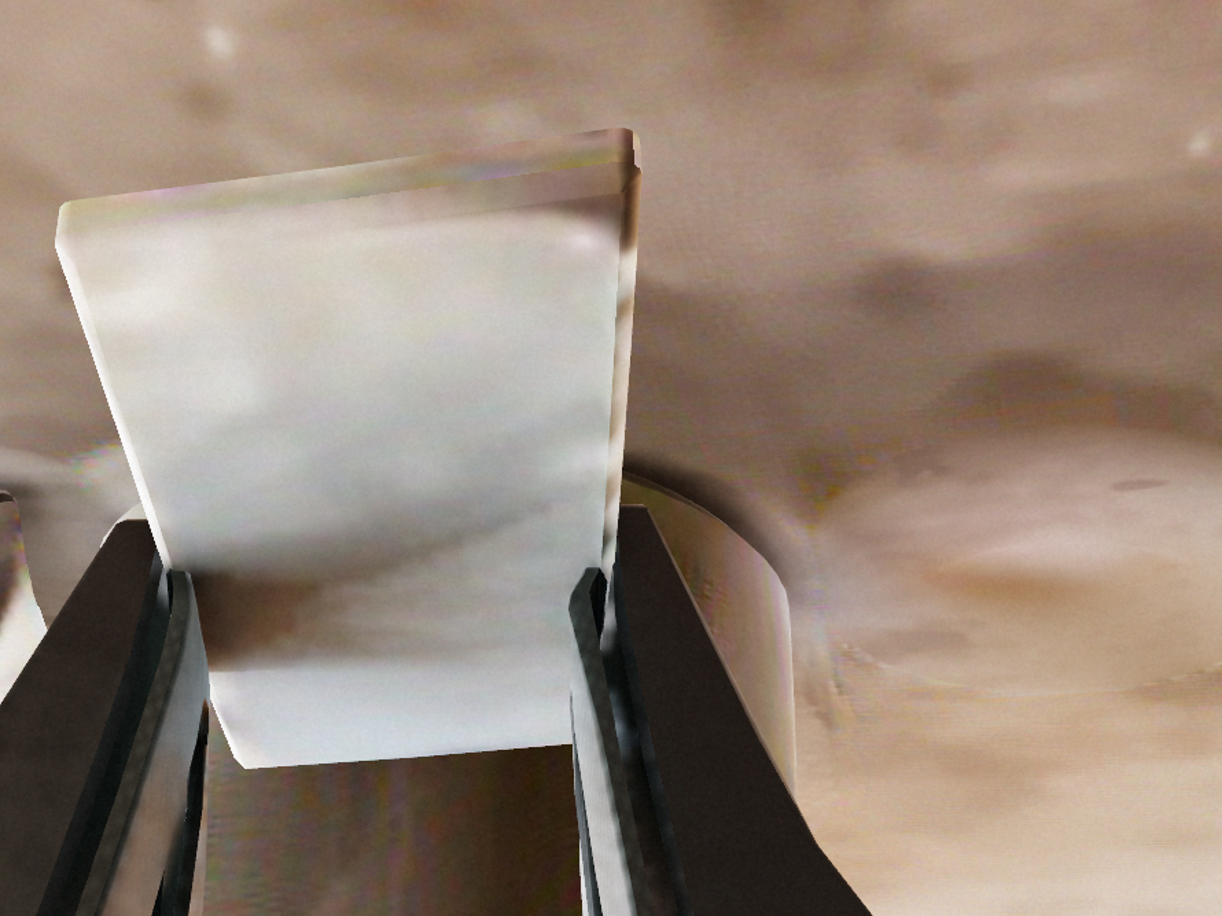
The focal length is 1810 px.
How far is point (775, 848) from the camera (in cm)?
8.9
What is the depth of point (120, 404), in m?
0.096
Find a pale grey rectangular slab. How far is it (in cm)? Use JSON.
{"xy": [455, 427], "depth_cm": 9.7}
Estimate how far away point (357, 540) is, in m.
0.109
